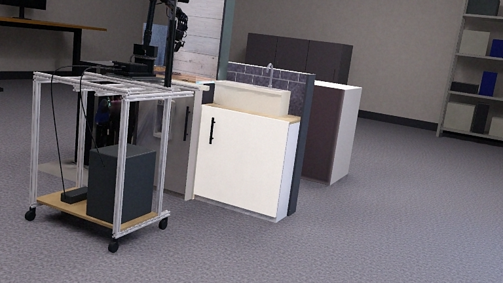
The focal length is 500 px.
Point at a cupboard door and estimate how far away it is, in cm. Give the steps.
Pixel: (234, 168)
Endpoints: (233, 205), (246, 113)
Apparent size = √((246 − 233)² + (205 − 113)²) = 93 px
Real size ≈ 45.6 cm
Depth = focal length × real size / apparent size = 500 × 45.6 / 93 = 245.2 cm
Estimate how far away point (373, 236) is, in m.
2.32
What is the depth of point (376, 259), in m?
2.07
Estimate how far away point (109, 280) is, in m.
1.64
